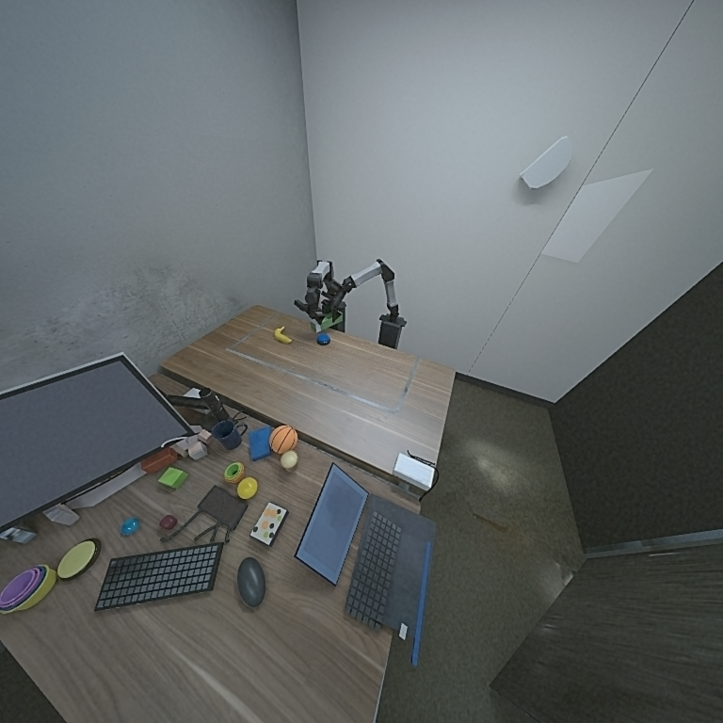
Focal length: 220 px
Query: What distance is there between the point at [184, 242] and the computer keyboard seen at [194, 578]?
Result: 1396mm
Query: What's the distance from my viewpoint to the blue block seen at [260, 448]?
Result: 896mm
Query: How far is the computer keyboard seen at [194, 578] from me, looking through this camera?
Result: 620mm
Query: Guess how far the point at [438, 619] is from the lens.
Result: 1163mm
Query: What depth does the camera see the white power box seen at [417, 468] at?
Result: 814mm
